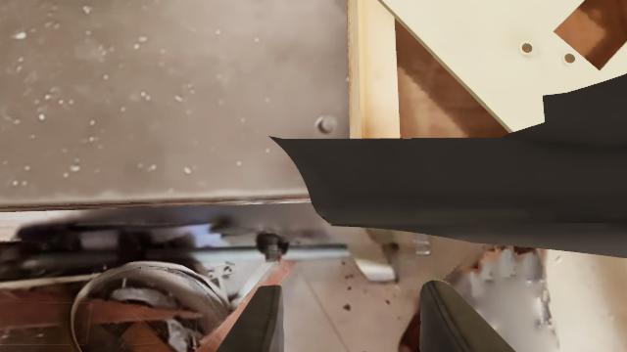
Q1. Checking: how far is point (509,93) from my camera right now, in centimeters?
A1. Its depth is about 17.4cm.

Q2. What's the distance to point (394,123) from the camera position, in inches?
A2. Estimated at 6.9in.

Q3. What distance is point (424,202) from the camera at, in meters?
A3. Estimated at 0.018m.

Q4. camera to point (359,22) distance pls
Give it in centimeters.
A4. Point (359,22) sits about 18.3cm away.

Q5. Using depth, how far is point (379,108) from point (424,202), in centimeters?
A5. Looks like 16.0cm.

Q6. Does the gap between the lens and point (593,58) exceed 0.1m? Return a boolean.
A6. true

